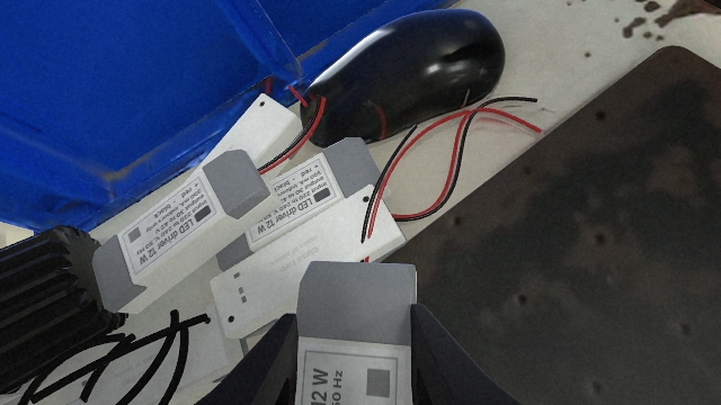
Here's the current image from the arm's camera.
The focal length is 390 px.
The vector from the spot at pixel (x=259, y=65) to the upturned driver box at (x=273, y=282) has a length of 13.0 centimetres.
The depth offset of the upturned driver box at (x=273, y=282) relative to the spot at pixel (x=388, y=298) is 7.9 centimetres.
Comparing how far the spot at pixel (x=595, y=223) and the spot at pixel (x=259, y=65) are from the camera, the nearer is the spot at pixel (x=595, y=223).
The distance separating the spot at pixel (x=681, y=394) and the spot at pixel (x=304, y=235) is roughly 15.2 centimetres.
Straight-line distance, the spot at pixel (x=595, y=223) to the spot at pixel (x=388, y=298): 11.0 centimetres.
